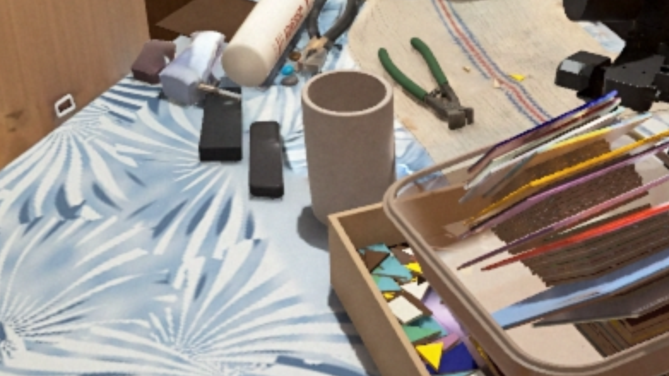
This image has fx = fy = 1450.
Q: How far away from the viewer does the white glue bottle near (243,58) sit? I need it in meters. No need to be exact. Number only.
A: 1.7
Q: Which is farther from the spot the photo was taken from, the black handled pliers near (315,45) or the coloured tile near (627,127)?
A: black handled pliers
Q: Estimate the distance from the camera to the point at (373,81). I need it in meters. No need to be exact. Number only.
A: 1.5
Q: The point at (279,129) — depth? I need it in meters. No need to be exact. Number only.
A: 1.6
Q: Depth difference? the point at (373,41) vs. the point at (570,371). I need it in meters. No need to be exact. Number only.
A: 0.7
